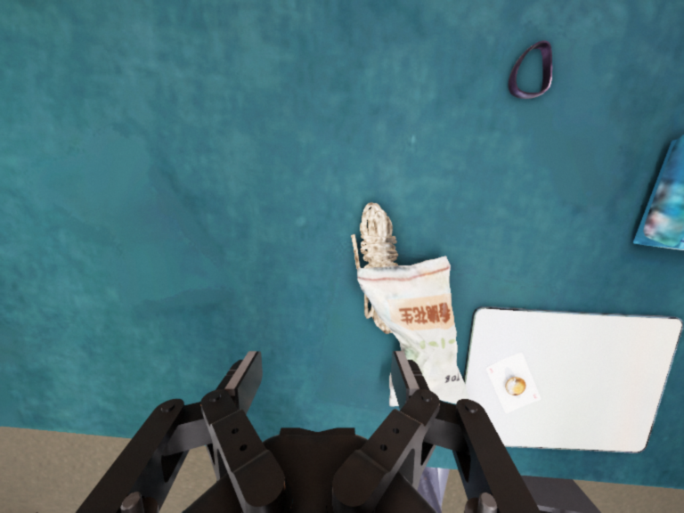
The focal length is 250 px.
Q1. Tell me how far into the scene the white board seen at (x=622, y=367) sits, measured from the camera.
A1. 14.8 inches

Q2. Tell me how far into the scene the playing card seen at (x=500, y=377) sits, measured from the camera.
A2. 14.9 inches

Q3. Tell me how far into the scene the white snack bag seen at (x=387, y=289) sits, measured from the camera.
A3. 12.2 inches

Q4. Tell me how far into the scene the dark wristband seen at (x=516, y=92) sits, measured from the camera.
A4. 12.1 inches

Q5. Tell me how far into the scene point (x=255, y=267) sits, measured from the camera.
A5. 13.9 inches

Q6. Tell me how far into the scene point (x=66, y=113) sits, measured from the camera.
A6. 12.5 inches

